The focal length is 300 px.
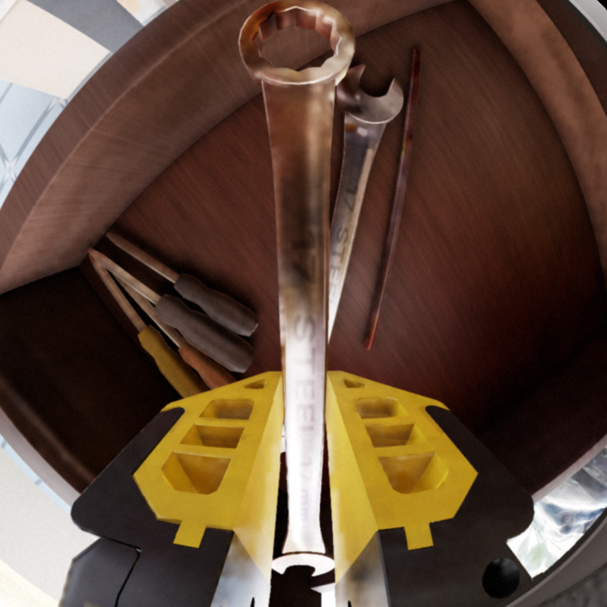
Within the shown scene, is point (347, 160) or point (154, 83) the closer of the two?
point (154, 83)

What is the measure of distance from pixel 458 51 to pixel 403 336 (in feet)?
0.632

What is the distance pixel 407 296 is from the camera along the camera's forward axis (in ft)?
0.581

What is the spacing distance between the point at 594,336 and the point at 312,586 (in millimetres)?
314

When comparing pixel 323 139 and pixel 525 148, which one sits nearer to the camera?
pixel 323 139

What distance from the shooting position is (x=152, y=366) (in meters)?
0.191

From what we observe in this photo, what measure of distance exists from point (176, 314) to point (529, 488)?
25.2cm

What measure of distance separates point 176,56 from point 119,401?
172 mm

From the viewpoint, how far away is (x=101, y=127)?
80 mm

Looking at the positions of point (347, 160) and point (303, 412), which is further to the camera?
point (347, 160)

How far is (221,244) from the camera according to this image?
6.66 inches

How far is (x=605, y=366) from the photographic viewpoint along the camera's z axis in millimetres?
154

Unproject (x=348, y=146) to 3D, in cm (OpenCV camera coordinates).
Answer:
(2.4, -8.4, 14.6)

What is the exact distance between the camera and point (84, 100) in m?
0.073

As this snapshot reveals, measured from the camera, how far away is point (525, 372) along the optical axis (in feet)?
0.634

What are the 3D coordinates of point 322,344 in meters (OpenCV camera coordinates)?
(0.005, 0.012, 0.085)

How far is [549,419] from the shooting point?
16.5 cm
